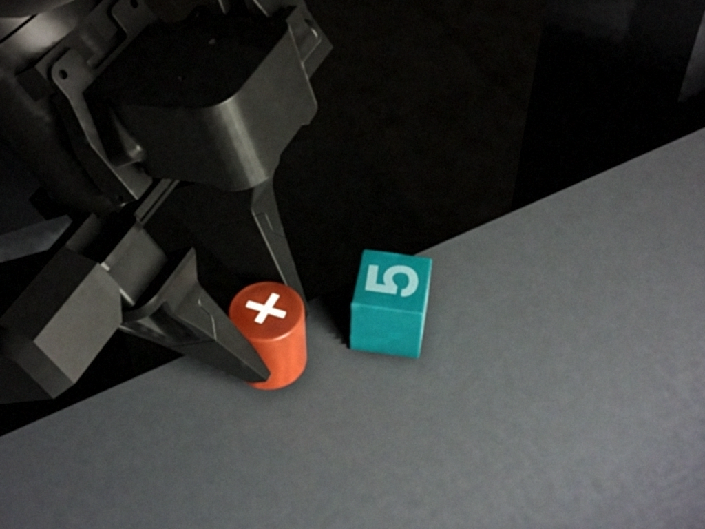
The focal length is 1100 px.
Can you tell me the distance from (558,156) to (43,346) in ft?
1.882

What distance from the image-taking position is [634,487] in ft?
1.356

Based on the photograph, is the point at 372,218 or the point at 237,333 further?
the point at 372,218

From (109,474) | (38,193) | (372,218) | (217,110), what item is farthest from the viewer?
(372,218)

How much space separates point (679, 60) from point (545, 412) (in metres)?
0.312

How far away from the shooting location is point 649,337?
46.0 centimetres

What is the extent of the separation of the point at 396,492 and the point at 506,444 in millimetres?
48

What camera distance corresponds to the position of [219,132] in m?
0.318

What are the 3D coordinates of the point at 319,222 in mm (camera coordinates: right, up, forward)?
(-37, 46, 1200)

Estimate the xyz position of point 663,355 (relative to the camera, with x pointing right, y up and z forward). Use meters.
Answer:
(0.129, -0.037, 0.454)

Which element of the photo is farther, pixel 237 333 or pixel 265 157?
pixel 237 333

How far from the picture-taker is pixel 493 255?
48.9 cm

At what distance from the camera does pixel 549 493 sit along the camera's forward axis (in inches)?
16.19

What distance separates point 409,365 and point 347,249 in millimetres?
729

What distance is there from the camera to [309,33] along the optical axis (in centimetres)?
34.6

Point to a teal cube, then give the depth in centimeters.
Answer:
[388, 322], 43.5 centimeters

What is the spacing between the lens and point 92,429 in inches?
16.83

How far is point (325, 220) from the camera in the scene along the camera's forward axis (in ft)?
3.943
